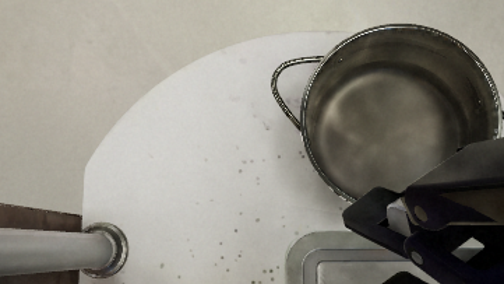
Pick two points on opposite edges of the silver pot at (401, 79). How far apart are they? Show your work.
Physical size ≈ 12.8 cm
Edges: (304, 145), (481, 60)
Apparent size = sqrt((481 - 304)^2 + (145 - 60)^2) = 196 px
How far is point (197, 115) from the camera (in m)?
0.37
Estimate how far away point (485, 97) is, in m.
0.29
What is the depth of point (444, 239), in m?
0.13
